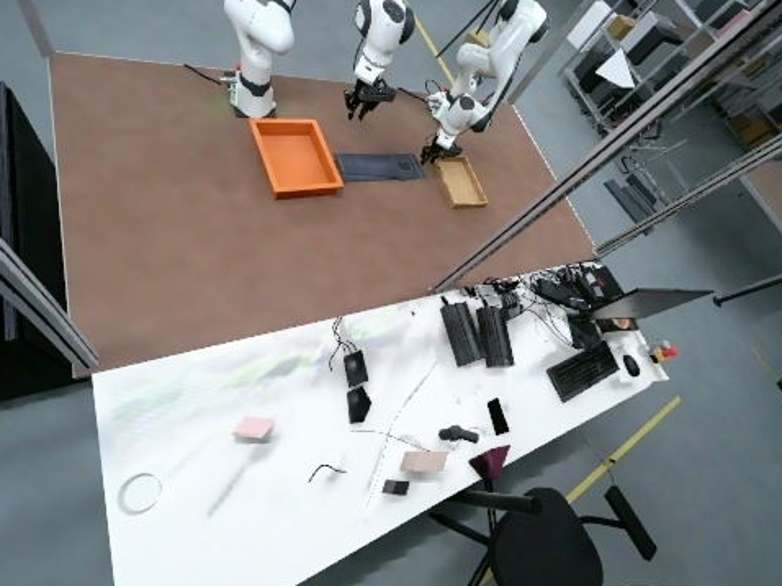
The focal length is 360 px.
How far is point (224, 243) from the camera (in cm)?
124.6
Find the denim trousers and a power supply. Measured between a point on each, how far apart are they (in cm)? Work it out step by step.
Denim trousers: pixel (404, 167), depth ~ 173.6 cm
Power supply: pixel (494, 336), depth ~ 147.1 cm
Offset across the image ~ 85.9 cm
Depth offset = 173.6 - 147.1 = 26.5 cm
Straight-line distance = sqrt(offset across the image**2 + depth offset**2) = sqrt(85.9**2 + 26.5**2) = 89.9 cm
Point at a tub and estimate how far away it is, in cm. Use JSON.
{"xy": [308, 167], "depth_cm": 151.8}
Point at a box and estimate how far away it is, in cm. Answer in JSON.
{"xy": [462, 187], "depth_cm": 184.3}
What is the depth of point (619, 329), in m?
1.801
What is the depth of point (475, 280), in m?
1.614
